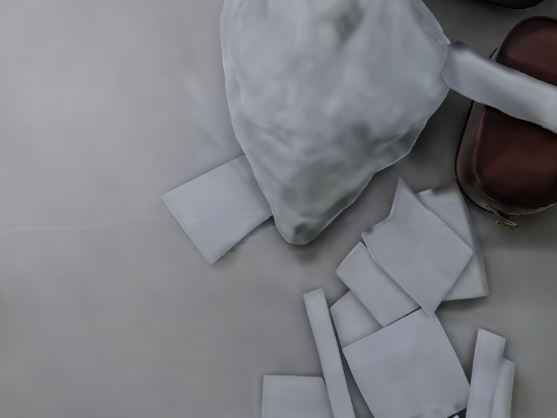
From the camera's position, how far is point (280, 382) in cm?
67.5

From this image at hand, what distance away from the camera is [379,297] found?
65.5cm

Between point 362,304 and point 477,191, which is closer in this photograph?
point 477,191

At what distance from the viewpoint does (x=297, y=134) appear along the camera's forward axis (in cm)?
60.3

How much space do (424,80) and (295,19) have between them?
164 mm

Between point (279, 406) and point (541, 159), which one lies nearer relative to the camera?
point (541, 159)

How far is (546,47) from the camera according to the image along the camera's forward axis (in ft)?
1.938

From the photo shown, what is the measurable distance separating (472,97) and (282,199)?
0.253 m

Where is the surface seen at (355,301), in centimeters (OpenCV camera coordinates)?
(10.0, 12.0, 67.3)

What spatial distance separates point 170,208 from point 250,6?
0.295 meters

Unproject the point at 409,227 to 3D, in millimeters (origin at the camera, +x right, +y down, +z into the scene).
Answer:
(164, 23, 652)

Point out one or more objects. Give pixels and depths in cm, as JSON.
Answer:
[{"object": "brown pouch", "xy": [513, 117], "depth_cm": 59.1}, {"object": "white plastic bag", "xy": [360, 66], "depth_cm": 58.7}, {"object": "small white sheet", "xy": [434, 257], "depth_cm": 64.2}]

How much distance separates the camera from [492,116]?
0.594 metres

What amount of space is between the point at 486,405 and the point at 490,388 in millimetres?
20

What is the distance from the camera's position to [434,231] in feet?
2.110

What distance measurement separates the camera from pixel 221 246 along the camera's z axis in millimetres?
712

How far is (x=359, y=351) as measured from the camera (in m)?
0.652
